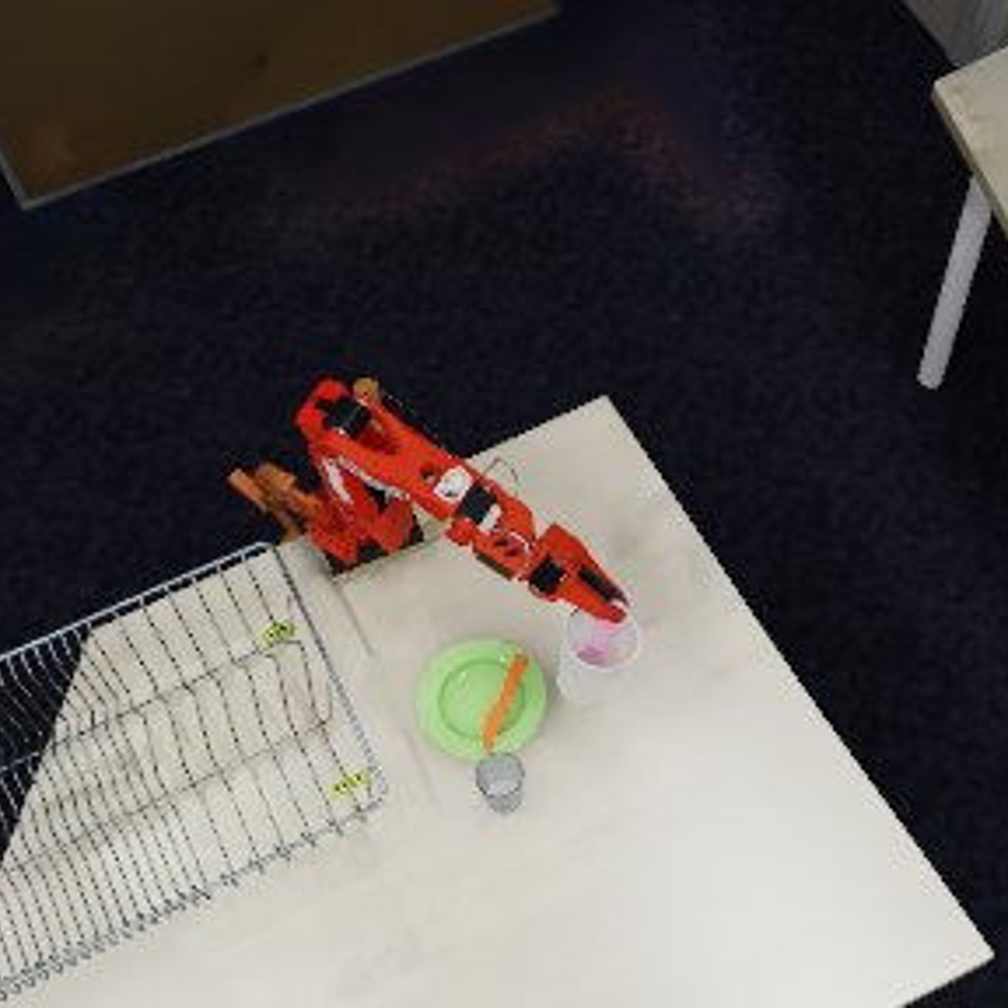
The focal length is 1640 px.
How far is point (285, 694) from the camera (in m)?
1.586
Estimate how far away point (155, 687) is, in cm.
162.7
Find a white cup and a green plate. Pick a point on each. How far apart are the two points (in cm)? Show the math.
White cup: at (579, 628), depth ≈ 153.1 cm
Green plate: at (449, 680), depth ≈ 164.7 cm
Offset in the image plane ≈ 15.3 cm
Depth offset = 164.7 − 153.1 = 11.6 cm
Distance = √(offset in the image plane² + depth offset²) = √(15.3² + 11.6²) = 19.2 cm
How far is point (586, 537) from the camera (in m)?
1.737
